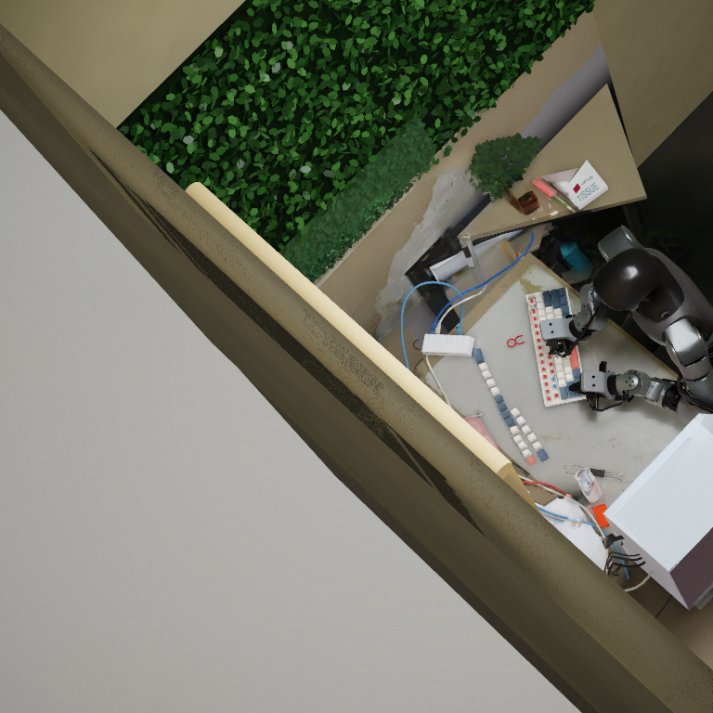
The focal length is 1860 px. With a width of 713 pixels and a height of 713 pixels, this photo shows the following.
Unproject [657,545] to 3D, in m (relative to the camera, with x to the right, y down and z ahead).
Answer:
(0.627, 0.393, 3.867)

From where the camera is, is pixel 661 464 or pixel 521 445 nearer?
pixel 661 464

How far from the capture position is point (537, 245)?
4.964 meters

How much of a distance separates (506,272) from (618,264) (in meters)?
1.054

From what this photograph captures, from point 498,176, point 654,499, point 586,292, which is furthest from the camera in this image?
point 498,176

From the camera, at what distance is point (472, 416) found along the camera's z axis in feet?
14.737

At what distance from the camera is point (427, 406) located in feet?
10.174

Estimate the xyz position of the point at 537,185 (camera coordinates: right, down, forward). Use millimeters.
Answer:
(455, -430, 4662)

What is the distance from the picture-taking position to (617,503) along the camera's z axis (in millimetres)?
3922

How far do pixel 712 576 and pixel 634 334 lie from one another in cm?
72.9

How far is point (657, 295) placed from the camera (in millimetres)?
4078

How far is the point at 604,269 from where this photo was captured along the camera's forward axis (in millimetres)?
3979

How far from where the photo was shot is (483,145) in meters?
4.664

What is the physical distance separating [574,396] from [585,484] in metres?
0.260

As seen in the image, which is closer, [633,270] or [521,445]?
[633,270]

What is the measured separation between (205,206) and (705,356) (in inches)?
52.63

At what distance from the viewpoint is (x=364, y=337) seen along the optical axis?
3180 millimetres
